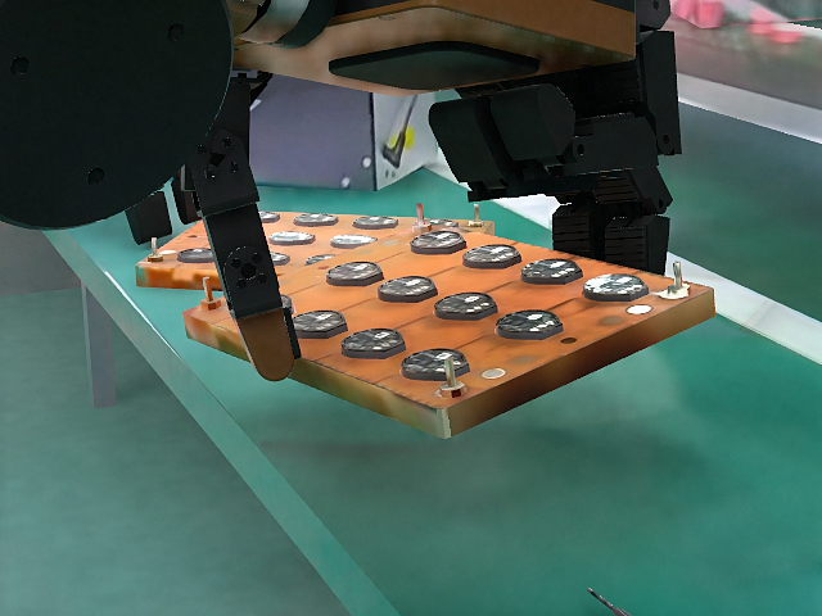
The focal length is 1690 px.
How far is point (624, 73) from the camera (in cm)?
65.0
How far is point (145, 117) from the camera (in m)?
0.408
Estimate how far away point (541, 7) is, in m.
0.589
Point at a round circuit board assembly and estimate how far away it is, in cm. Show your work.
Location: (419, 243)
Endpoints: (410, 243), (466, 243)
Apparent size = 466 − 410 = 56 px
Actual size ≈ 2.8 cm
Depth = focal length × actual size / apparent size = 1690 × 2.8 / 56 = 84.5 cm
